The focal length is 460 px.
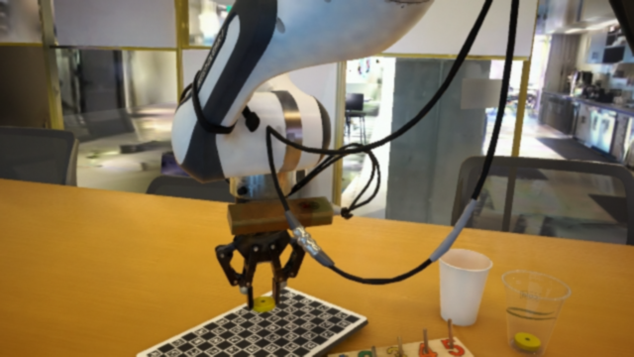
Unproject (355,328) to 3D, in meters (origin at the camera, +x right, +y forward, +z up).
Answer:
(0.060, 0.718, -0.236)

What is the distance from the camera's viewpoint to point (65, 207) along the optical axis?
51.76 inches

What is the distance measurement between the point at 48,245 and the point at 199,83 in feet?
2.719

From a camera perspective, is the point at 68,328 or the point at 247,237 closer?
the point at 247,237

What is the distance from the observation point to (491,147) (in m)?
0.328

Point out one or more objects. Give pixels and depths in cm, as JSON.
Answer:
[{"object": "clear plastic cup", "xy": [531, 326], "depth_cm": 67.0}, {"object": "yellow disc", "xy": [259, 302], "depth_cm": 69.8}, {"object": "white cup", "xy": [463, 292], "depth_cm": 74.7}]

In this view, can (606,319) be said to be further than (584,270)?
No

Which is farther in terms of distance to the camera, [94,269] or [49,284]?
[94,269]

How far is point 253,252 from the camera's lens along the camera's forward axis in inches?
25.86

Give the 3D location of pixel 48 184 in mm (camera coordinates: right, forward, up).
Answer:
(-909, 1543, -22)

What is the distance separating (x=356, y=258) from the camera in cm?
102.7

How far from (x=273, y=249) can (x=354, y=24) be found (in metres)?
0.408

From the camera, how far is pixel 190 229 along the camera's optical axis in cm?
117.3

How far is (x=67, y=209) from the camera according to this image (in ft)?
4.259

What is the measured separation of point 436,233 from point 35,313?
0.898 metres

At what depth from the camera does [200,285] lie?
0.884m

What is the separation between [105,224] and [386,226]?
742mm

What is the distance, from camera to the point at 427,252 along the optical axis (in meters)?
1.071
